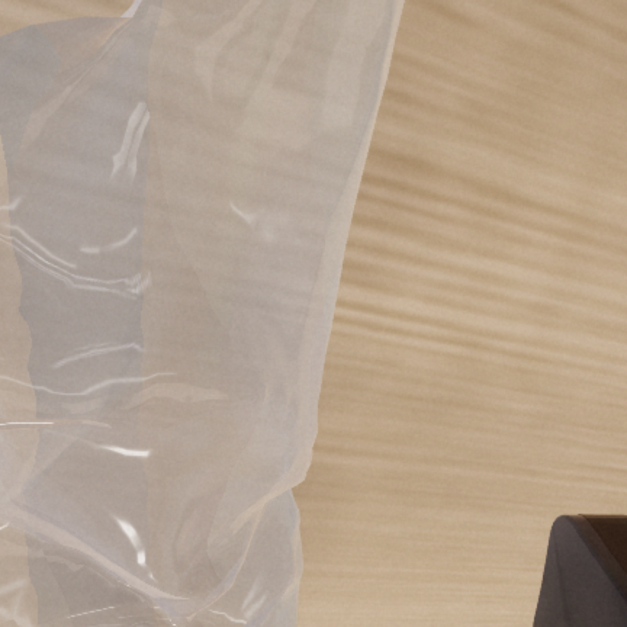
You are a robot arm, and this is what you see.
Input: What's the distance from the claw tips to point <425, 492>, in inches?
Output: 4.6
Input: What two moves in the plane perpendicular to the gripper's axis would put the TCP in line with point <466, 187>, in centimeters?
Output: 5.4 to the right, 2.6 up
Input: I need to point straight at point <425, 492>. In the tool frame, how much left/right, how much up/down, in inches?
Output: 2.3 to the right, 2.2 down
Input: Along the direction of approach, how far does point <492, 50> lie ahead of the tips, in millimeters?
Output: 66
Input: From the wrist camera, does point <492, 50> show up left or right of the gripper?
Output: right
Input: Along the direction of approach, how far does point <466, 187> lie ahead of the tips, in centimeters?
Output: 7.0
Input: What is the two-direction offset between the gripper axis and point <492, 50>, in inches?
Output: 2.2 to the right, 2.1 up
